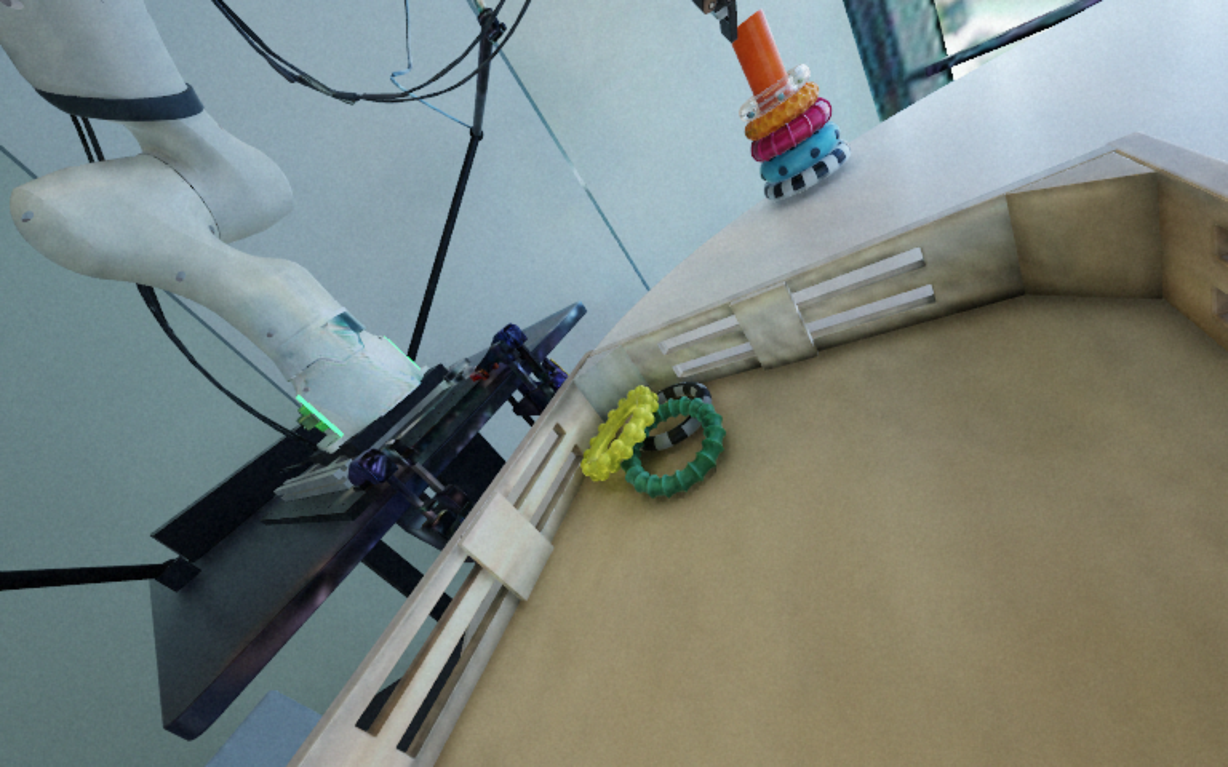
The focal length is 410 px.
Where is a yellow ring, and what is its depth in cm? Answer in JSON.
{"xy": [597, 464], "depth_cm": 24.2}
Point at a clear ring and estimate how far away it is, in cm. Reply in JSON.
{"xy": [789, 83], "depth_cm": 45.4}
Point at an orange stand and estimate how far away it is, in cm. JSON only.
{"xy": [761, 53], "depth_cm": 45.9}
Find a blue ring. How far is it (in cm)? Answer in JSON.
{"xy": [801, 160], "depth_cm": 48.4}
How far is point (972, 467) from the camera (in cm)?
14.0
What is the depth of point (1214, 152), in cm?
19.4
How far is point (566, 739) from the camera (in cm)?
14.6
